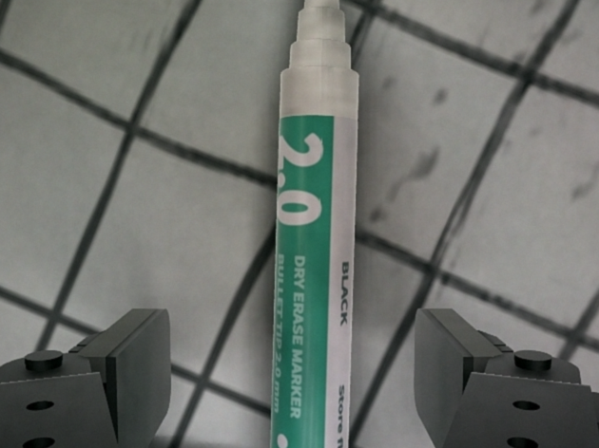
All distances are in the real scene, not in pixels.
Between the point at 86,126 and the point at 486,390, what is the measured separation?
0.113m

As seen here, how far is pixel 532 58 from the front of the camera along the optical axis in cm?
14.6

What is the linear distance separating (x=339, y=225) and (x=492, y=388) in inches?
2.70

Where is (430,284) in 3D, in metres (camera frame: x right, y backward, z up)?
(0.031, -0.150, -0.014)

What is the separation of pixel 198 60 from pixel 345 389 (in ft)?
0.263

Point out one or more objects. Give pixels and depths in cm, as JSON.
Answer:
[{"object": "marker", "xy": [306, 101], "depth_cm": 12.9}]

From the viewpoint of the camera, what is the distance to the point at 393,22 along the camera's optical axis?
0.145 meters

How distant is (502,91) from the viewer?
0.480 feet

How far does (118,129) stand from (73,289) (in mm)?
39

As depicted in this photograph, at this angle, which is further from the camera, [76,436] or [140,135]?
[140,135]

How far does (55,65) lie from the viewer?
14.5 centimetres

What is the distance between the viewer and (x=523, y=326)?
151mm

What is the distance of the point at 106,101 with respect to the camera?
0.479 ft

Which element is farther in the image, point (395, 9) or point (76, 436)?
point (395, 9)

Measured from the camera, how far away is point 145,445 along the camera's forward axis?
0.375 feet

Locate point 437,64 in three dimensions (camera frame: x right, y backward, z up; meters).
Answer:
(0.032, -0.146, 0.037)

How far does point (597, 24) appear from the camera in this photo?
0.144 m
